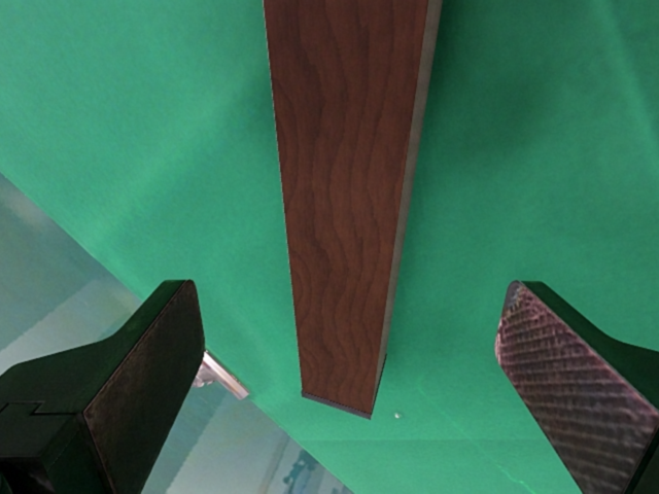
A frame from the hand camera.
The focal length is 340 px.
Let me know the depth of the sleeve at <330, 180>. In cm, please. 11.3 cm.
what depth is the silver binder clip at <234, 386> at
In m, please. 0.326 m.
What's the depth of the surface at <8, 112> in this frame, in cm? 21.0 cm.
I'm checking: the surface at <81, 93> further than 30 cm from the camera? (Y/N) N.
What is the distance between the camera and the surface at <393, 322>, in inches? 8.1 in.
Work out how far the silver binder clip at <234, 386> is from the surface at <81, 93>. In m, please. 0.261 m.
